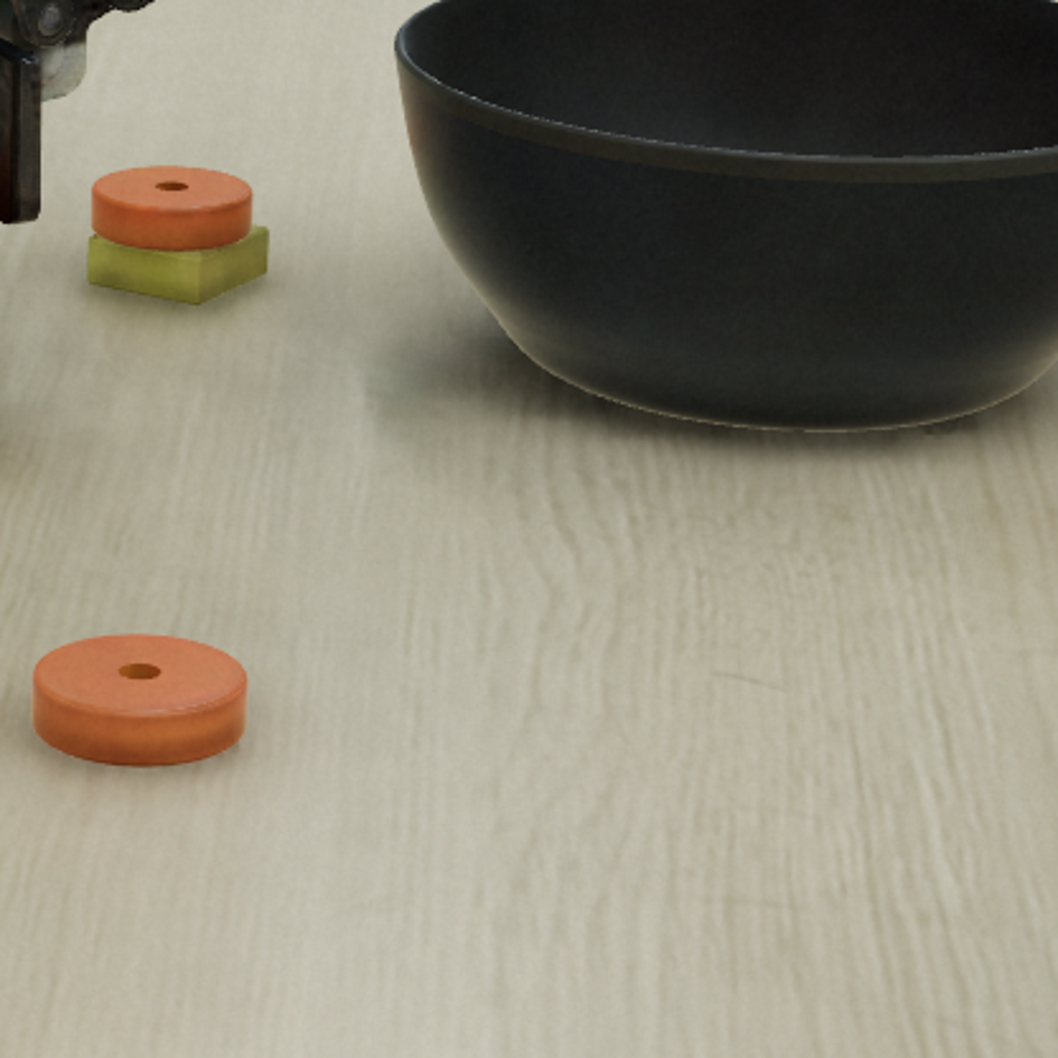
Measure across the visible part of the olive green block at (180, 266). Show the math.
Physical size ≈ 4.2 cm
Edges: (86, 273), (266, 261)
Size in the image = √((266 - 86)² + (273 - 261)²) = 180 px
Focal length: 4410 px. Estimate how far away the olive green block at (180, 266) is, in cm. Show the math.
Distance from the camera = focal length · physical size / size in the image = 4410 · 4.2 / 180 = 102.9 cm
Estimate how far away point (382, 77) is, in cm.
118.6
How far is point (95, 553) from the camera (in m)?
0.837
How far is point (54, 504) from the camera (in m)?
0.862
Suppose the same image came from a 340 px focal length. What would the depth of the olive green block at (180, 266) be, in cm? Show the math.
Distance from the camera = focal length · physical size / size in the image = 340 · 4.2 / 180 = 7.9 cm
